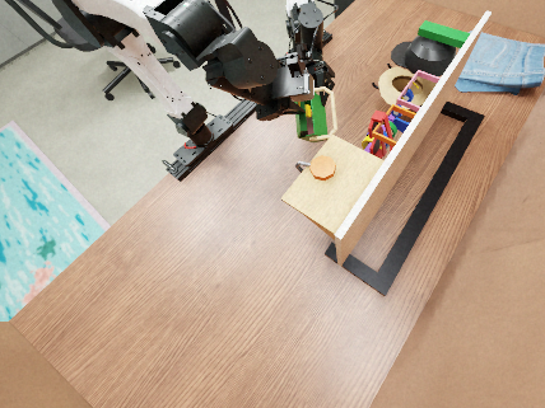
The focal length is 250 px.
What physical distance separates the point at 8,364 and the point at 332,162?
79.9cm

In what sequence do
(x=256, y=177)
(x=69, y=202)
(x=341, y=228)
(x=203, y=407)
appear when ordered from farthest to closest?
(x=69, y=202), (x=256, y=177), (x=203, y=407), (x=341, y=228)

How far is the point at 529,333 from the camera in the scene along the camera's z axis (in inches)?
8.77

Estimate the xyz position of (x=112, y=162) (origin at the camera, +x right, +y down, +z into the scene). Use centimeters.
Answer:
(-107.5, -31.5, 200.9)

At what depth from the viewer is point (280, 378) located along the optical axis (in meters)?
0.562

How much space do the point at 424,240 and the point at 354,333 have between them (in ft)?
0.915

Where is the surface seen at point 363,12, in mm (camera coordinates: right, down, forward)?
(396, -816, 941)

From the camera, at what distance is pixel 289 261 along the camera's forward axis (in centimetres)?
64.8

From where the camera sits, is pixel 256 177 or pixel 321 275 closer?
pixel 321 275

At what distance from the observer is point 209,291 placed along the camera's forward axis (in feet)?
2.226

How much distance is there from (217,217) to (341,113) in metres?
0.510

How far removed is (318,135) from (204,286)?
0.477m

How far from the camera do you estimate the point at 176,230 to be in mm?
772

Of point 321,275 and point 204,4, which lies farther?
point 321,275

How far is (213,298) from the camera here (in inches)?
26.37

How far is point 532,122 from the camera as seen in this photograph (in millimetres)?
535

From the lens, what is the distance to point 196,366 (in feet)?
2.042
